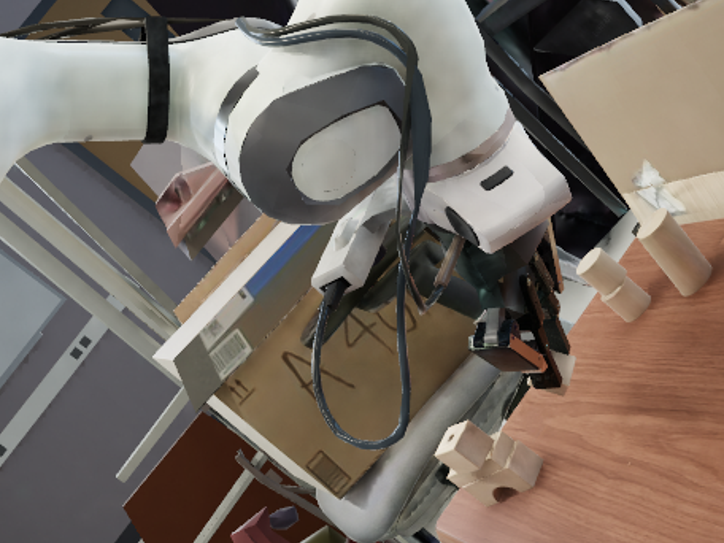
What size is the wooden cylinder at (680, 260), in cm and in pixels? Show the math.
True size ≈ 6.7 cm
Edges: (648, 218), (701, 286)
Size in pixels = √((701 − 648)² + (286 − 218)²) = 86 px
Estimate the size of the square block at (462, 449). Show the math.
True size ≈ 4.1 cm
Edges: (453, 469), (475, 425)
Size in pixels = √((475 − 453)² + (469 − 425)²) = 49 px
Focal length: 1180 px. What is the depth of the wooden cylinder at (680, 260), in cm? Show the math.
Depth = focal length × true size / size in pixels = 1180 × 6.7 / 86 = 91.9 cm
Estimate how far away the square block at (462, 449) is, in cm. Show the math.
Depth = focal length × true size / size in pixels = 1180 × 4.1 / 49 = 98.7 cm
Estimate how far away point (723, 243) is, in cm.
93.6
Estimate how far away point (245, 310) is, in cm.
178.1
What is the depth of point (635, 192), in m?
1.09
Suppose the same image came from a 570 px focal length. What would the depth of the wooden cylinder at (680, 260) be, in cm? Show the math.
Depth = focal length × true size / size in pixels = 570 × 6.7 / 86 = 44.4 cm
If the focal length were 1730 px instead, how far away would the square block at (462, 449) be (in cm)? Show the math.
Depth = focal length × true size / size in pixels = 1730 × 4.1 / 49 = 144.8 cm
